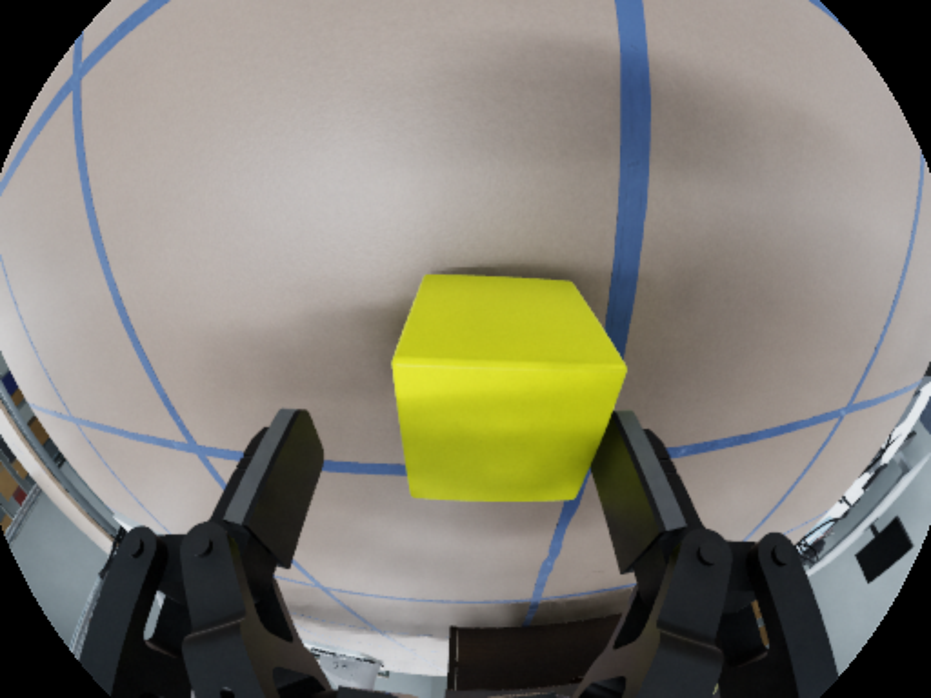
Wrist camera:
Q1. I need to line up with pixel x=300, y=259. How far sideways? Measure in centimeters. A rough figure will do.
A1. left by 5 centimetres

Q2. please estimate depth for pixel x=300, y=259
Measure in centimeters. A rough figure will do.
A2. around 11 centimetres

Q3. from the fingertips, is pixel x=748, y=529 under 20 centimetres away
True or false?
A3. false

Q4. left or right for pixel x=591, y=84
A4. right

